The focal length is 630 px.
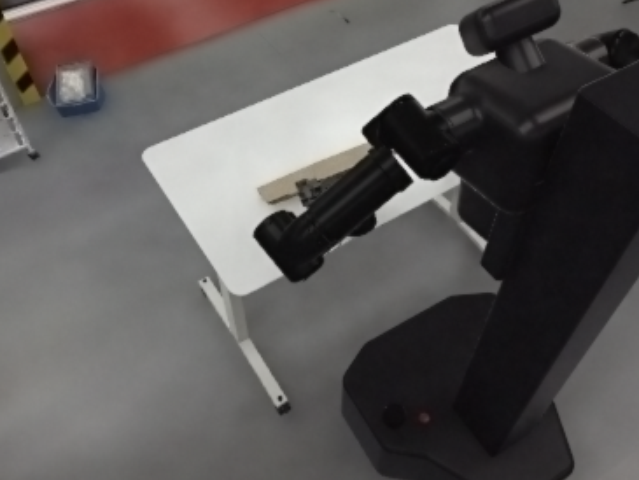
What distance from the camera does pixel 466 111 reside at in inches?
41.20

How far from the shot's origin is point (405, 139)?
1.04m

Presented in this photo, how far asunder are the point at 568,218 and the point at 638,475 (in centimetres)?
135.3

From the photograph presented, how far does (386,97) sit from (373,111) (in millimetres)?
78

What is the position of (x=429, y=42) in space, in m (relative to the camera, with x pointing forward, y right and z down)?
(2.123, 0.374, -0.671)

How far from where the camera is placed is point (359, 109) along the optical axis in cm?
191.4

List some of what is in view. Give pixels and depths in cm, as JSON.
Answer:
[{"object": "blue bin", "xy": [90, 107], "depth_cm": 309.8}]

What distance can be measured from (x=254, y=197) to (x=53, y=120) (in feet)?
6.18

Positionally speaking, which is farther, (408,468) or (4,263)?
(4,263)

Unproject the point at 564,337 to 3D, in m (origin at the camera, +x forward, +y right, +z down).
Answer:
(1.201, 0.467, 0.184)

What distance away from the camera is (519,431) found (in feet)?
5.39

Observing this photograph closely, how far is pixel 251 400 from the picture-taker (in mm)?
2163

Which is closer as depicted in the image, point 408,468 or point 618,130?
point 618,130

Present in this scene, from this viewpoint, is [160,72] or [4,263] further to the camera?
[160,72]

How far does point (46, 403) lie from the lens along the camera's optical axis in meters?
2.17

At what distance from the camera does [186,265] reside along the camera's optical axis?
2.53 meters

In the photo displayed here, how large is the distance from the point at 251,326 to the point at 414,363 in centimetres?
70.6

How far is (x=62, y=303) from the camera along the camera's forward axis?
95.30 inches
